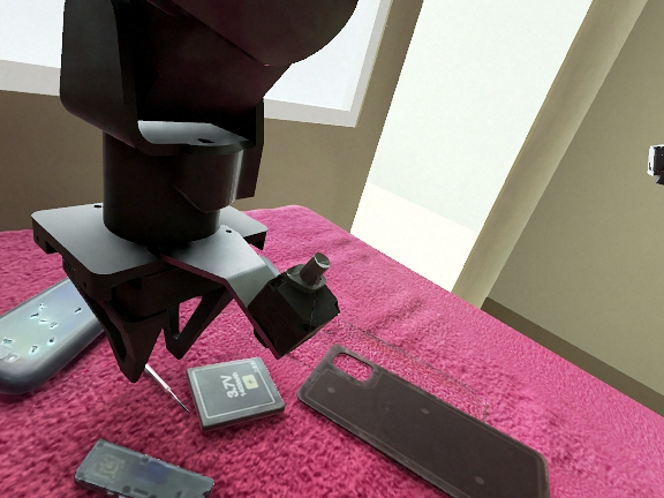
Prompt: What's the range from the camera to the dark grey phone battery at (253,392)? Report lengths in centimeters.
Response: 24.0 centimetres.

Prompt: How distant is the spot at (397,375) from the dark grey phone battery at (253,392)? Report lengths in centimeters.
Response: 11.9 centimetres.

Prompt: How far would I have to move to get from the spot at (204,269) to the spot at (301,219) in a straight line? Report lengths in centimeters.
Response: 40.2 centimetres.

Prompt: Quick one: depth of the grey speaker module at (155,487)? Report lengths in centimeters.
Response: 17.3 centimetres.

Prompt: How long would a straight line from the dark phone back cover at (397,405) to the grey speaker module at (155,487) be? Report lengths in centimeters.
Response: 16.4 centimetres.

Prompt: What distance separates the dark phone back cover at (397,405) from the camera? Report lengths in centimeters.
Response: 27.3 centimetres.

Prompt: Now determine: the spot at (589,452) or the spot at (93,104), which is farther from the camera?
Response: The spot at (589,452).

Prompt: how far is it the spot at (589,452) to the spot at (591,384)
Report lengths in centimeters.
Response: 10.7 centimetres.

